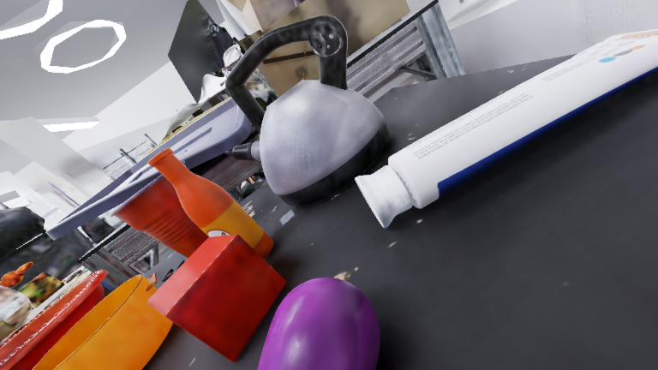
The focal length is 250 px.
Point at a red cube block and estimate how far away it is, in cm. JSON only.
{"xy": [208, 282], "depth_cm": 12.8}
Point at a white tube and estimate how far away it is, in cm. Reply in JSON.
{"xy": [506, 127], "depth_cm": 11.8}
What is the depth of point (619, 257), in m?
0.074
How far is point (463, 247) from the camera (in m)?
0.107
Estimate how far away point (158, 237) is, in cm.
23.6
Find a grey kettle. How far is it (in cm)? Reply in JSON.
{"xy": [325, 134], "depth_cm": 20.5}
